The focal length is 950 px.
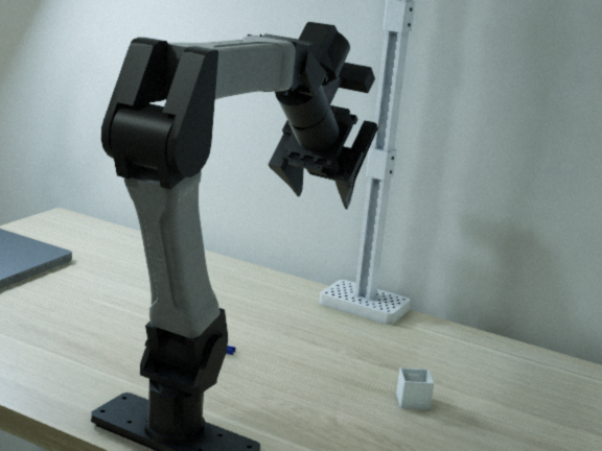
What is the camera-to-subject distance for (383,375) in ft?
4.280

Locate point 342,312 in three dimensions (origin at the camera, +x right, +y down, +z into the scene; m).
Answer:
(0.065, 0.138, 1.495)

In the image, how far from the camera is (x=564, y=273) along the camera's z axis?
142.2cm

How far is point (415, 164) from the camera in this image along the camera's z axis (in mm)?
1499

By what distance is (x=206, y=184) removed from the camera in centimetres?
170.8

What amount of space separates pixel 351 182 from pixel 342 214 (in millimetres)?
310

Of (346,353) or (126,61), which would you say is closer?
(126,61)

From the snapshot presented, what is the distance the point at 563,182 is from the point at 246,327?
515mm

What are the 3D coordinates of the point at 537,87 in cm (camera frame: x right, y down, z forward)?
(34.4, -20.1, 137.6)

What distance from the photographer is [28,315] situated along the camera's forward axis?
138.4 centimetres

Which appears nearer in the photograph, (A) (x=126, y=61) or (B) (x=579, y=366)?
(A) (x=126, y=61)

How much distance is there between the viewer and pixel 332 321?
1.461 meters

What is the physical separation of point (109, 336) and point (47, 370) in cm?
12.6

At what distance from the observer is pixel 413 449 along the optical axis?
44.48 inches

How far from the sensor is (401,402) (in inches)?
47.93

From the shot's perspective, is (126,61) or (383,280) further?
(383,280)

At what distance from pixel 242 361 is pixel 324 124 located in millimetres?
349
